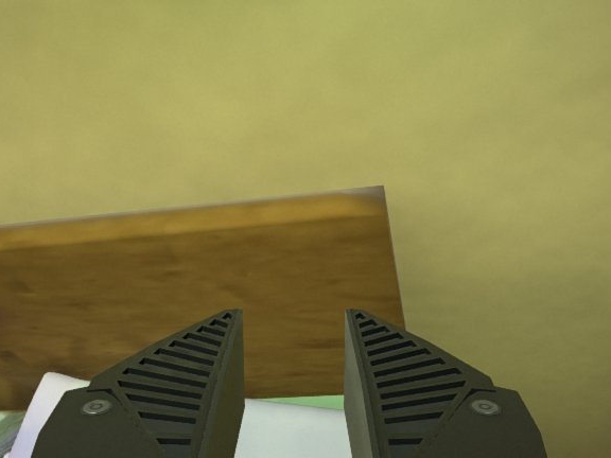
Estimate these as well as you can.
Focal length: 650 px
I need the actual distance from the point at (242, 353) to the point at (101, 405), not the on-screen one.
Around 0.049 metres.
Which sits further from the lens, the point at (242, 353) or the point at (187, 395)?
The point at (242, 353) is the more distant one.
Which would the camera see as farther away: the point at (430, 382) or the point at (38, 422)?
The point at (38, 422) sits farther back.
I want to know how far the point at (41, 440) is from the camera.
Estimated at 0.105 metres.
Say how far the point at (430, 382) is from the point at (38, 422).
Roughly 0.331 metres in a straight line.
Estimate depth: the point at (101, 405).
The point at (101, 405) sits about 0.116 metres away.
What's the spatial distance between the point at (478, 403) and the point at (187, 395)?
Around 0.054 metres.
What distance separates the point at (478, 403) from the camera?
It's 0.117 metres away.
